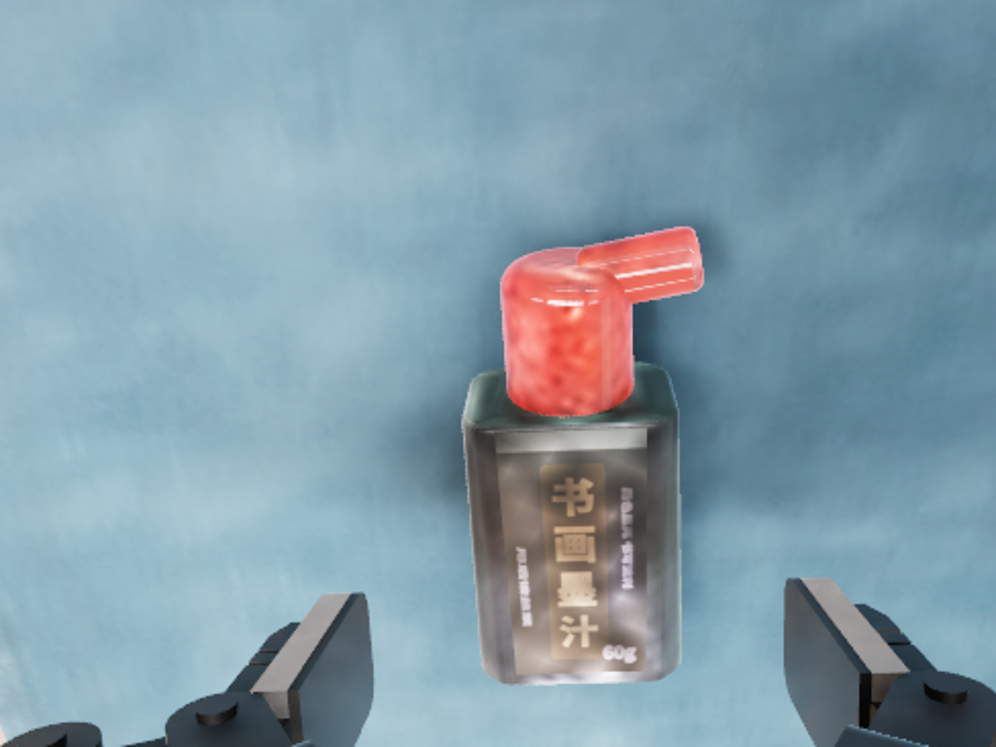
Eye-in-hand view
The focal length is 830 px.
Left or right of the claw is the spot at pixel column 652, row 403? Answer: Right, I think.
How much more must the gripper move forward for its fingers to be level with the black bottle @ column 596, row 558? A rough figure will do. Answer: 3 cm.
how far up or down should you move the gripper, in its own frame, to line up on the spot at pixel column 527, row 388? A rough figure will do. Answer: It's 4 cm up.
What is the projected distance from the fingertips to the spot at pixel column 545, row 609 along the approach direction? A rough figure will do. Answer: I'd say 3 cm.
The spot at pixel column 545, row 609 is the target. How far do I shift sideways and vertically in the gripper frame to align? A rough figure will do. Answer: Go 1 cm left and 1 cm down.
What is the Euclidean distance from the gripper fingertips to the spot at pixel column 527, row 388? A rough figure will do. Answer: Approximately 5 cm.
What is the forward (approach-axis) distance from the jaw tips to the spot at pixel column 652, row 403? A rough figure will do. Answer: 3 cm forward.
